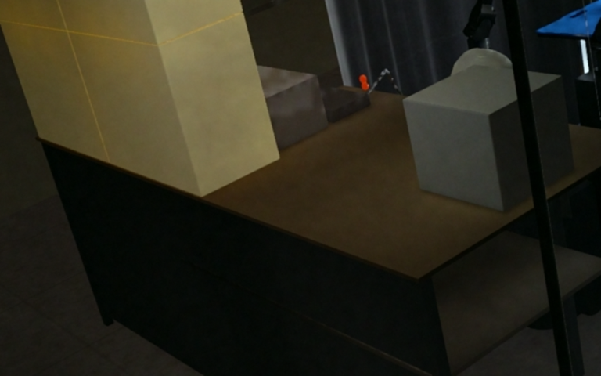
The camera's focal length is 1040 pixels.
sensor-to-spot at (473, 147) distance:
2.25 metres
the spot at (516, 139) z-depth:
2.24 metres
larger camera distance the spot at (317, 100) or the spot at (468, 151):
The spot at (317, 100)
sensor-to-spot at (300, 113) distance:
2.95 metres
